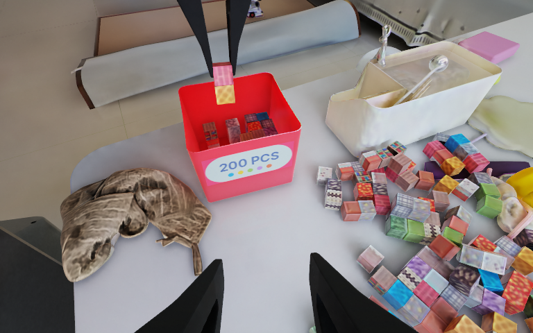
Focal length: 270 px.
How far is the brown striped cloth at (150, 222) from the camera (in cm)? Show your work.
Real size ≈ 18.3 cm
Endpoints: (62, 226), (210, 220)
Apparent size = √((210 - 62)² + (226 - 220)²) = 148 px
Distance = focal length × real size / apparent size = 270 × 18.3 / 148 = 33.4 cm
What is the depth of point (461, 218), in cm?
34.1
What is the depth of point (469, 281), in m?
0.274
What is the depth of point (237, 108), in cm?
43.8
